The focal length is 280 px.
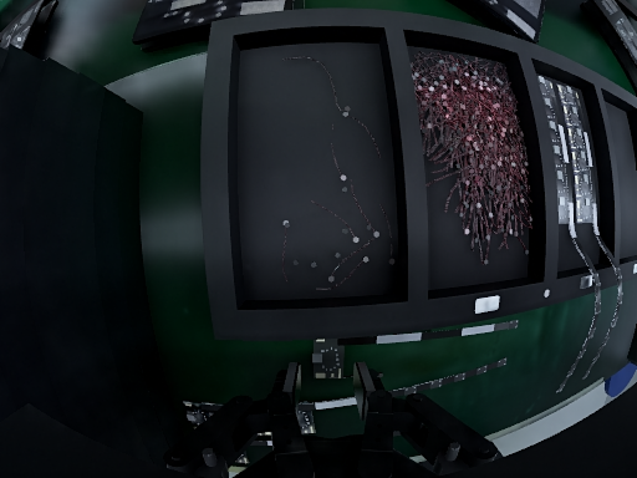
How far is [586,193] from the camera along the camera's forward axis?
172 mm

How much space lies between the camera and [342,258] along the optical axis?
7.00 inches

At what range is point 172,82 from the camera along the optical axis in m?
0.18

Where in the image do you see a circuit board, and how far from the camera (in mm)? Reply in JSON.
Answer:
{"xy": [330, 356], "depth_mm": 189}

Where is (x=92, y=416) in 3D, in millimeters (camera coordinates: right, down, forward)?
(-133, 104, 100)

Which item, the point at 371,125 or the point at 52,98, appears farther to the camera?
the point at 371,125

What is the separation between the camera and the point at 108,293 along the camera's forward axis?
0.466 ft

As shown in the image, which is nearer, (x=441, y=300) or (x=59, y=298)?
(x=59, y=298)

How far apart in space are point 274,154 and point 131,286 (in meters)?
0.14

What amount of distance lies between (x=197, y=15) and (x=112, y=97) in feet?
0.34

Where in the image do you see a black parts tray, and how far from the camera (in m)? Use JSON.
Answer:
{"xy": [351, 182], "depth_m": 0.175}

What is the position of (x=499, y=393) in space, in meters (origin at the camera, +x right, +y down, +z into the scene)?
(0.172, 0.147, 0.196)

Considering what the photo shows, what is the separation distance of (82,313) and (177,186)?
111 millimetres

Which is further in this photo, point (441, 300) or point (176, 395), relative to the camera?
point (176, 395)

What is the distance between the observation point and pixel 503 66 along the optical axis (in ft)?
0.55

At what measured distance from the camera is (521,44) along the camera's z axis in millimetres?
146

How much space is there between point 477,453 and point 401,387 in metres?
0.13

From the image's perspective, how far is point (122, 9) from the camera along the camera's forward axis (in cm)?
19.4

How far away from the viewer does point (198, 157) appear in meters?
0.18
